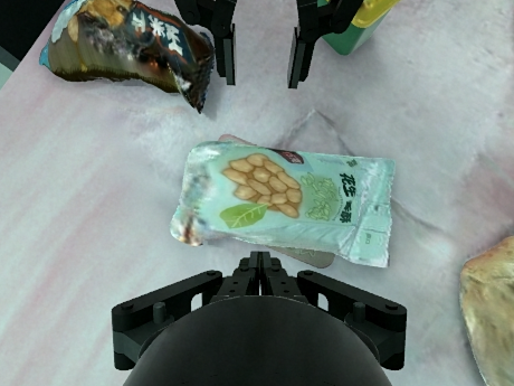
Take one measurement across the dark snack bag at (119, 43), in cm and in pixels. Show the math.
Real span ≈ 17.5 cm
Edge pixels: (53, 27), (213, 66)
Span in pixels = √((213 - 53)² + (66 - 27)²) = 165 px
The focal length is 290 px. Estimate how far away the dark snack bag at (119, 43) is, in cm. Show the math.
Depth = focal length × real span / span in pixels = 290 × 17.5 / 165 = 30.8 cm
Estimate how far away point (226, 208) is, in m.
0.278
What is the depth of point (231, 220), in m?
0.277
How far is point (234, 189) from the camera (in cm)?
27.7
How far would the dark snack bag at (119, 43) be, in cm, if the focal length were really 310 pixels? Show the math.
Depth = focal length × real span / span in pixels = 310 × 17.5 / 165 = 32.9 cm
